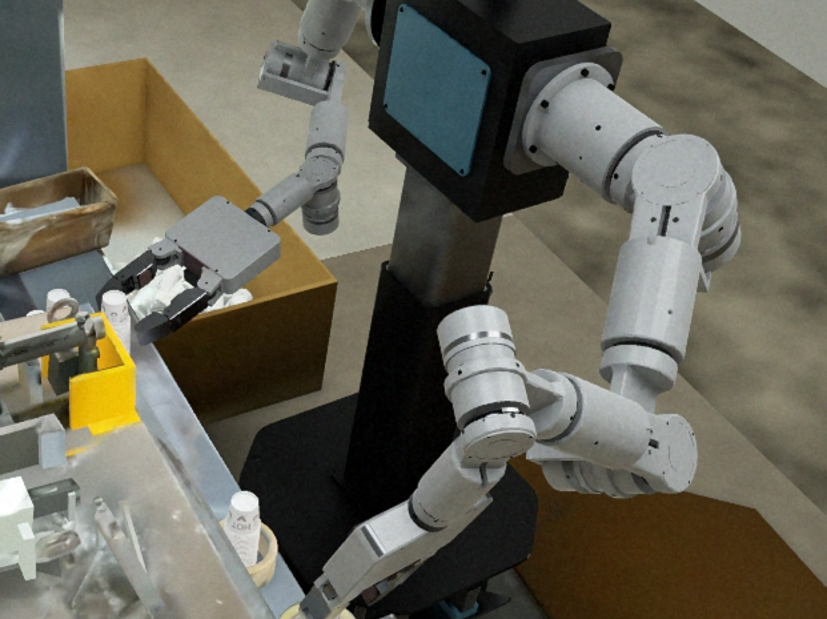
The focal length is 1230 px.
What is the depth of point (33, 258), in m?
2.10
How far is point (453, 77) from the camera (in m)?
1.71
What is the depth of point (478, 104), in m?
1.68
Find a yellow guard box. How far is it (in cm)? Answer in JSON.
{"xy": [103, 405], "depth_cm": 158.1}
